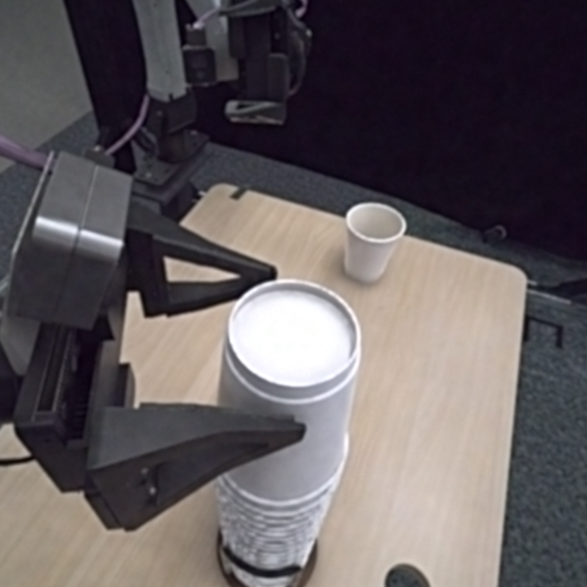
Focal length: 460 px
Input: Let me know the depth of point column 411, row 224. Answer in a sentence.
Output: Point column 411, row 224 sits about 6.6 feet away.
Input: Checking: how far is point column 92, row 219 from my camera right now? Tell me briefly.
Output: 0.4 feet from the camera.
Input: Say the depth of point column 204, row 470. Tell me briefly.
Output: Looks like 0.6 feet.
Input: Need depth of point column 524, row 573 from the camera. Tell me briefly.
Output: 3.8 feet, roughly.
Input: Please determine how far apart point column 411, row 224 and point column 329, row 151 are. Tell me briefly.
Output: Close to 1.6 feet.
